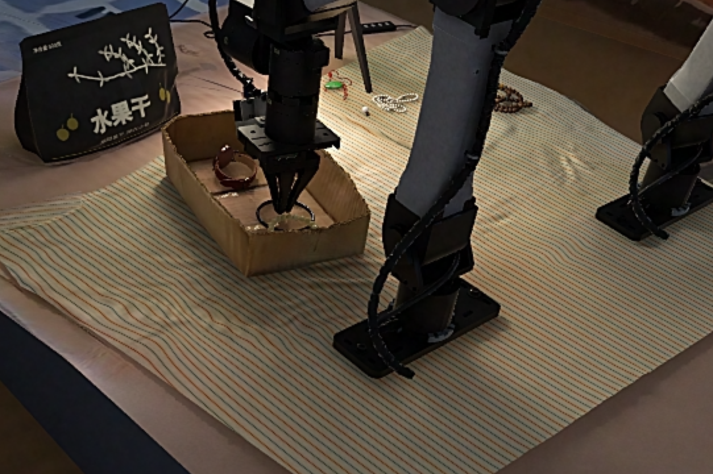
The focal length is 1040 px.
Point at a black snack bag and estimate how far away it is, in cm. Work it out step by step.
Position in the image: (83, 82)
Opposite edges: (79, 23), (111, 147)
Size in pixels = √((111 − 79)² + (147 − 23)²) = 128 px
True size ≈ 15.0 cm
Distance from the camera = focal length × true size / size in pixels = 1040 × 15.0 / 128 = 121.9 cm
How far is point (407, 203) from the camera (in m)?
1.00
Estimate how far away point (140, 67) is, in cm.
130.8
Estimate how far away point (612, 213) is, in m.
1.32
